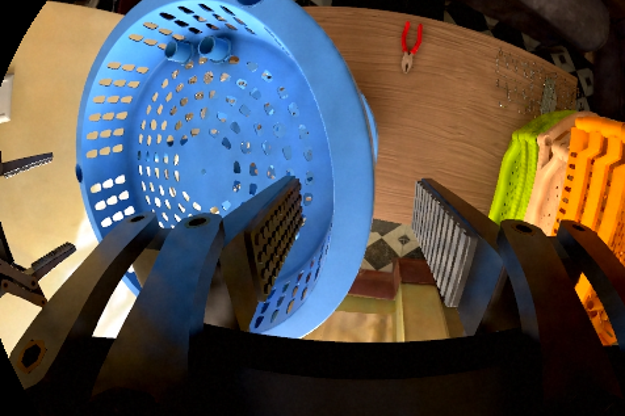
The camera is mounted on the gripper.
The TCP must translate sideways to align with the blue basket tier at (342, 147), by 8 millimetres to the left.
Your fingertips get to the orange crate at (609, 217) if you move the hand 331 millimetres to the right, 33 millimetres down and 81 millimetres forward.
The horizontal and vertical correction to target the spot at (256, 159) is 77 millimetres to the left and 7 millimetres up.
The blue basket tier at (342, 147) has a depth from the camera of 107 millimetres.
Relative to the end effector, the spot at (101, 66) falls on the left.
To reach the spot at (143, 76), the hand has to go left.
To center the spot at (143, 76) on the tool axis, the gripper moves 201 millimetres to the left and 98 millimetres up.
